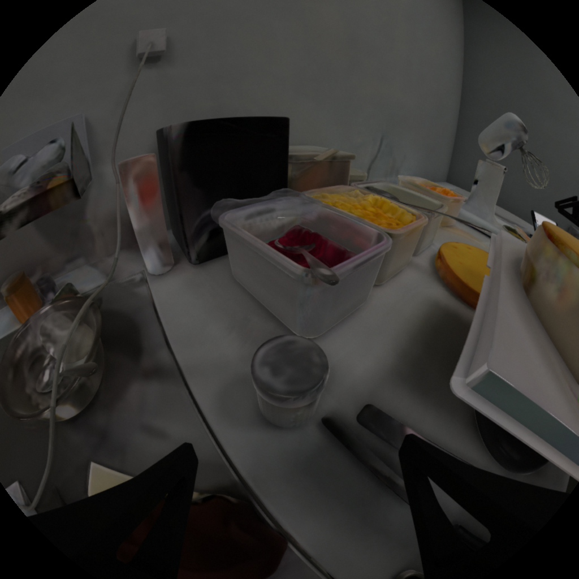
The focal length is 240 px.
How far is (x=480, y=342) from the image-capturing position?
0.11 meters

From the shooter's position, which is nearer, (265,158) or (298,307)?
(298,307)

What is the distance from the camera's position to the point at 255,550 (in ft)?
0.33

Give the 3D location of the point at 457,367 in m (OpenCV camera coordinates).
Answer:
(0.087, 0.041, 0.099)

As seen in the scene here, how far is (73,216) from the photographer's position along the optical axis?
13.79 inches

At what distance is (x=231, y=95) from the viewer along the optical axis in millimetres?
419

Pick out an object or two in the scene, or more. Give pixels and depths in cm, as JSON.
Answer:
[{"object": "white cake stand", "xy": [494, 356], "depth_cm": 8.6}, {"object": "narrow dark utensil", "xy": [380, 470], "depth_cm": 15.8}, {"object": "red fruit tub", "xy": [285, 210], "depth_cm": 31.3}, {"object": "yellow diced fruit tub", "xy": [401, 250], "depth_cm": 34.7}]

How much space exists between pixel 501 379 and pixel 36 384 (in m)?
0.46

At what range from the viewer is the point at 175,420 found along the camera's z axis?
20.3cm

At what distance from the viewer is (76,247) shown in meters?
0.39

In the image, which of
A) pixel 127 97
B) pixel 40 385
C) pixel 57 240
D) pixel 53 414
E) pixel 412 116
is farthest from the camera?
pixel 412 116

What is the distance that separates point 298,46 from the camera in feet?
1.33

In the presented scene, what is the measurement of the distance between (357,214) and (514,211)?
1.56 metres

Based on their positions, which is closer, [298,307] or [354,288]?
[298,307]

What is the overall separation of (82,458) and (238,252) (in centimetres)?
32.7

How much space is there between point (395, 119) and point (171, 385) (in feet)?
3.73

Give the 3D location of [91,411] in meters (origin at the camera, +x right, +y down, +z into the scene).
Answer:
(-0.233, 0.144, 0.188)

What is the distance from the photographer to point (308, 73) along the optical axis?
47.5 centimetres
